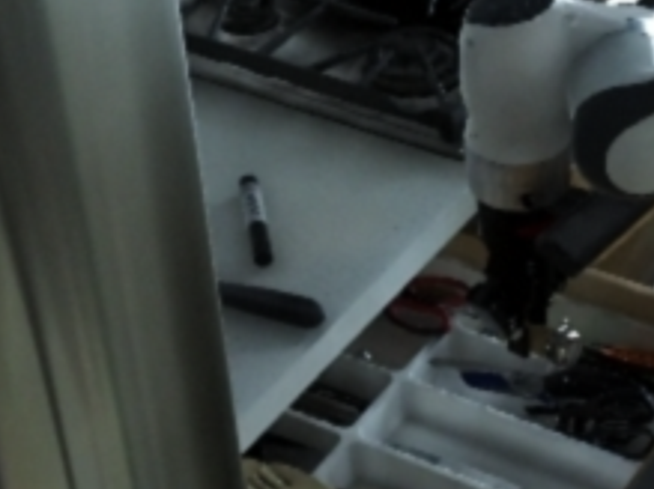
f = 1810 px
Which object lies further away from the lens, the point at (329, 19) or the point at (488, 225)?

The point at (329, 19)

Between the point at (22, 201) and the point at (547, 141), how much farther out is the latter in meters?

0.532 m

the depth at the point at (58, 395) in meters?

0.974 m

